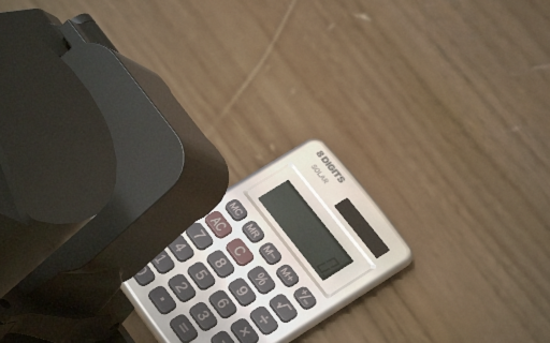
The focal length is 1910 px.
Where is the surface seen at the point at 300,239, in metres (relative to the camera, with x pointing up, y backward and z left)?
(-0.023, -0.636, -0.008)

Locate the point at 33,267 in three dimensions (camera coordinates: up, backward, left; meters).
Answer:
(-0.021, -0.420, 0.053)

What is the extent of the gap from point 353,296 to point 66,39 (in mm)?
174

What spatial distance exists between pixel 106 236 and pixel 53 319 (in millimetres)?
27

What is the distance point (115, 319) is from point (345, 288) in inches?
5.36

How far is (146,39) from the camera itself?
0.678 metres

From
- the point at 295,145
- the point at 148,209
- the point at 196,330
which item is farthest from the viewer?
the point at 295,145

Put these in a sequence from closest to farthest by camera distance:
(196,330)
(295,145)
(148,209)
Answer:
(148,209) → (196,330) → (295,145)

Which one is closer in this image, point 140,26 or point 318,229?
point 318,229

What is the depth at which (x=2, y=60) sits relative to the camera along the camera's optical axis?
41.9 centimetres

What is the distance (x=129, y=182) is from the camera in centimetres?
48.1

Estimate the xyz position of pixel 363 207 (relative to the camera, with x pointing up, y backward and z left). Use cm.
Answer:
(-1.2, -64.3, -3.0)

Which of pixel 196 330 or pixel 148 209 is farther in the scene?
pixel 196 330

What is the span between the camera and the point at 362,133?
2.181 feet

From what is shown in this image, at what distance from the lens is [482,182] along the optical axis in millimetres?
658

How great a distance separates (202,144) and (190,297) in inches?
5.37

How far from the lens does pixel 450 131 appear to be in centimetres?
66.7

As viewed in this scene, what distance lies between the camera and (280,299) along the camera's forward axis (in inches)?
24.57

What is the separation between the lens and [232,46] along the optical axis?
679 millimetres

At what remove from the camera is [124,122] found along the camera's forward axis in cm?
48.4

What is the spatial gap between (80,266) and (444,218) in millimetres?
200

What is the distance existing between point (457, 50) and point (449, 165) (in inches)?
1.85

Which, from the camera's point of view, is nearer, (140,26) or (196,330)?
(196,330)
